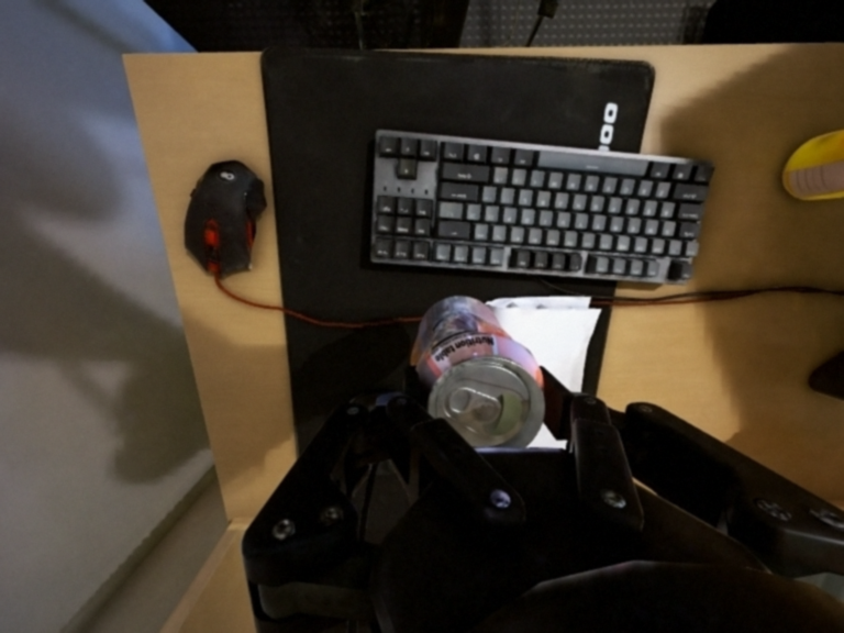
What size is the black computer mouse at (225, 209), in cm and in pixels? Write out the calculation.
Physical size ≈ 12.2 cm
Edges: (210, 271), (238, 160)
Size in pixels = √((238 - 210)² + (271 - 160)²) = 114 px
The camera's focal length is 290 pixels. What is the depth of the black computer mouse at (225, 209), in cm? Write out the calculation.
Depth = focal length · physical size / size in pixels = 290 · 12.2 / 114 = 31.0 cm
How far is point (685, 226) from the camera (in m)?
0.31
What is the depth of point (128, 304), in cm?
63.2
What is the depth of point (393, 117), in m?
0.31
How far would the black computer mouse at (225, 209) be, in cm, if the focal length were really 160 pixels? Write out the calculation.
Depth = focal length · physical size / size in pixels = 160 · 12.2 / 114 = 17.1 cm
